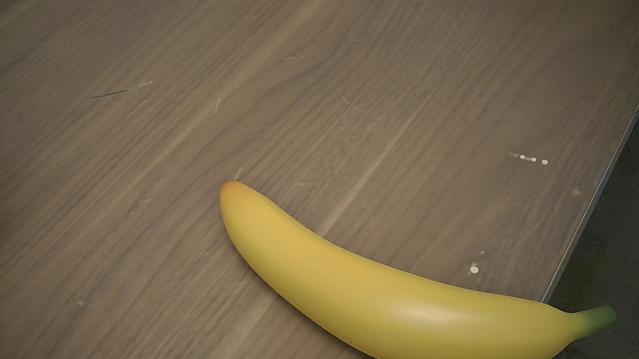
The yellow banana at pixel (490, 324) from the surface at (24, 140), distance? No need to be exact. about 29 cm
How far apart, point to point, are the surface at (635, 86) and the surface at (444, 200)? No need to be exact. about 15 cm
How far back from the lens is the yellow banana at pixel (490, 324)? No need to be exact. about 34 cm
